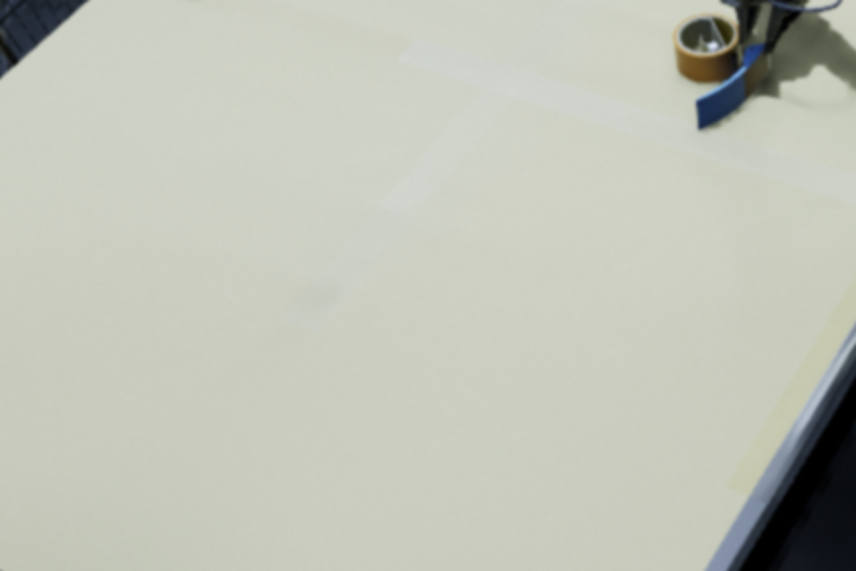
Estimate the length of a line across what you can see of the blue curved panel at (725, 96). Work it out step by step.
Physical size ≈ 14.3 cm
Edges: (701, 128), (764, 45)
Apparent size = √((764 - 701)² + (128 - 45)²) = 104 px
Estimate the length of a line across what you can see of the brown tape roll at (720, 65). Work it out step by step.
Physical size ≈ 8.9 cm
Edges: (674, 48), (740, 48)
Apparent size = 740 - 674 = 66 px
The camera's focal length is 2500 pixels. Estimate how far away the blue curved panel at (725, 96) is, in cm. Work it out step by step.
Distance = focal length · physical size / apparent size = 2500 · 14.3 / 104 = 343.8 cm
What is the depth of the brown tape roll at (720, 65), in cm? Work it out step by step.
Distance = focal length · physical size / apparent size = 2500 · 8.9 / 66 = 337.1 cm
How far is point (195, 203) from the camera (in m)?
3.286
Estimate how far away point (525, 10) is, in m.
3.538
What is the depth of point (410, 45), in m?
3.496
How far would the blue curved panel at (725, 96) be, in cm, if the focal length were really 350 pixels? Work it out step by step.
Distance = focal length · physical size / apparent size = 350 · 14.3 / 104 = 48.1 cm
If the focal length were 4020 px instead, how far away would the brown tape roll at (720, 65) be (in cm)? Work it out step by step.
Distance = focal length · physical size / apparent size = 4020 · 8.9 / 66 = 542.1 cm
